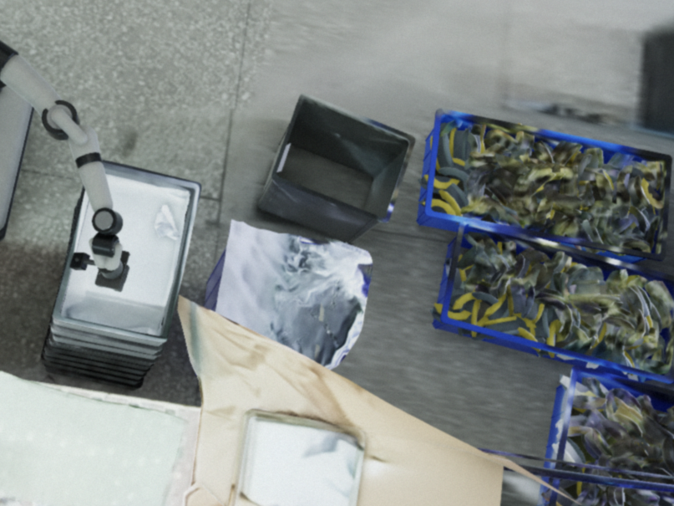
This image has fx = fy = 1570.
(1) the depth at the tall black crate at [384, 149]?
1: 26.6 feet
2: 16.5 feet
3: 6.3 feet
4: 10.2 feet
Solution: 2: 16.5 feet
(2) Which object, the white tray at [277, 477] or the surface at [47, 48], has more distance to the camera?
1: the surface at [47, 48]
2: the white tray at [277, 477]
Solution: 1: the surface at [47, 48]
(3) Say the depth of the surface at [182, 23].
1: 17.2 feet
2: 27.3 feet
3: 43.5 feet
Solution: 1: 17.2 feet
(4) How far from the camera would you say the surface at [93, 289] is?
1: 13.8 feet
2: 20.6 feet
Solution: 1: 13.8 feet
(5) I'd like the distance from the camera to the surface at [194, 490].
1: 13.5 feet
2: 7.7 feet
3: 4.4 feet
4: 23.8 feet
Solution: 1: 13.5 feet
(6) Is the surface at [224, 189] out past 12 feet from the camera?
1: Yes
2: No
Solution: 1: Yes
